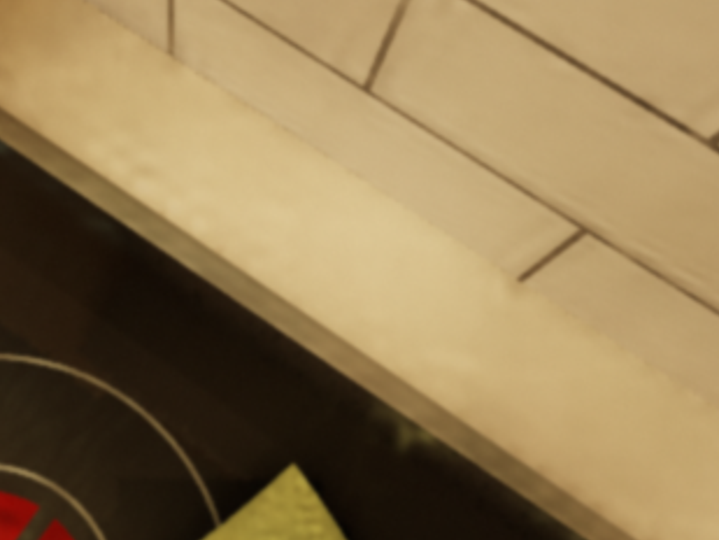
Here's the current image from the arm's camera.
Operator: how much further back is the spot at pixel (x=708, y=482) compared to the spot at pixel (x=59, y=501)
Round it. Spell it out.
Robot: Three centimetres
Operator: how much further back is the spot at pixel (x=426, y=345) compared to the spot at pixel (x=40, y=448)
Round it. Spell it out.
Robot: Three centimetres
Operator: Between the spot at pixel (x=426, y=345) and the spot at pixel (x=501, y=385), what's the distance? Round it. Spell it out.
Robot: Two centimetres
